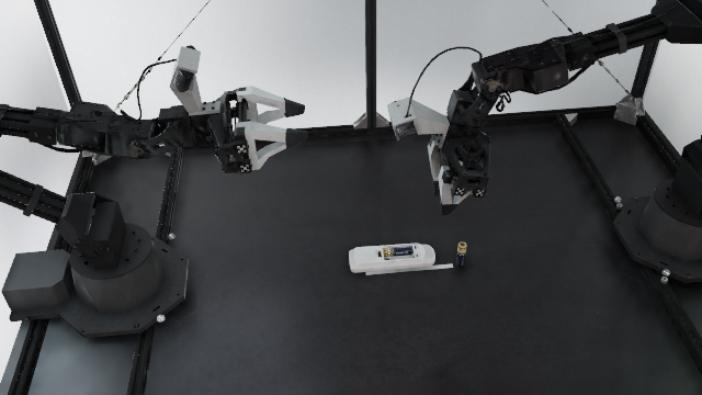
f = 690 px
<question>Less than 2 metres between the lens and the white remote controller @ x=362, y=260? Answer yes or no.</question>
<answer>Yes.</answer>
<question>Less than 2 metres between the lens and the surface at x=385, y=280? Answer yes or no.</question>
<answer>Yes.</answer>
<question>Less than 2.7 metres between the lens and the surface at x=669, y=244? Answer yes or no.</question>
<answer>Yes.</answer>
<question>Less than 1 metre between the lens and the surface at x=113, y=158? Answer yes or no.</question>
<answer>No.</answer>
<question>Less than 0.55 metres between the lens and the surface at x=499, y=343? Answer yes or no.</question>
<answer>No.</answer>
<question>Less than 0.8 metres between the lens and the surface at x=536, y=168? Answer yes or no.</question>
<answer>No.</answer>
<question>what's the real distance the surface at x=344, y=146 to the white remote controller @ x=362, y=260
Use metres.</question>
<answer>0.36</answer>
